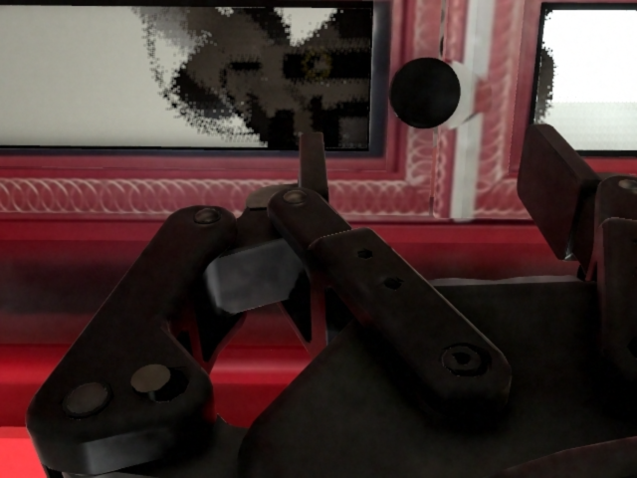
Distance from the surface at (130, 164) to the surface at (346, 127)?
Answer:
97 mm
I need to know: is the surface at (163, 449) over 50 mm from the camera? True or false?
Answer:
True
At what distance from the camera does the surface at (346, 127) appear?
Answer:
264 mm
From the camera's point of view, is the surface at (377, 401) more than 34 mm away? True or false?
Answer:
True
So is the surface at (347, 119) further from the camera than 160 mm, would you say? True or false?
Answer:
True
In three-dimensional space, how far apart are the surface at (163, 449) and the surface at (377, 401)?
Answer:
29 mm
